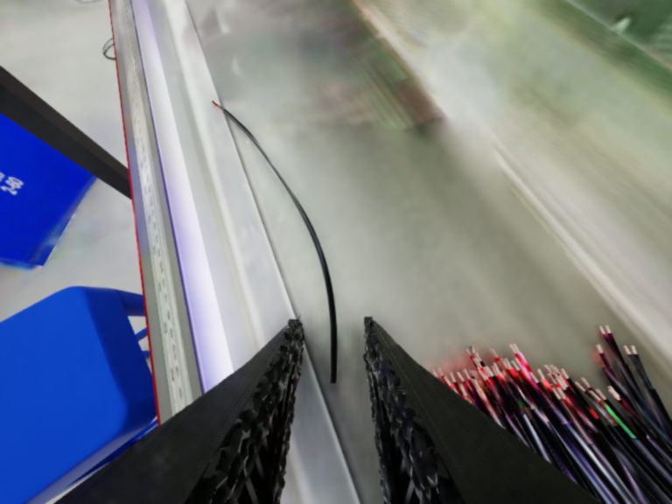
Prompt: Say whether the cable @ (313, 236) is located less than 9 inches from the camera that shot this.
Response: yes

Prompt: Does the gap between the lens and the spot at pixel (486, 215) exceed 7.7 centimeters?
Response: yes

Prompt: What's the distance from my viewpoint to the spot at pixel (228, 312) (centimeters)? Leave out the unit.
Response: 10.5

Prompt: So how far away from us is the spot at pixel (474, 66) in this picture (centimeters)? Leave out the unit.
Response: 15.9

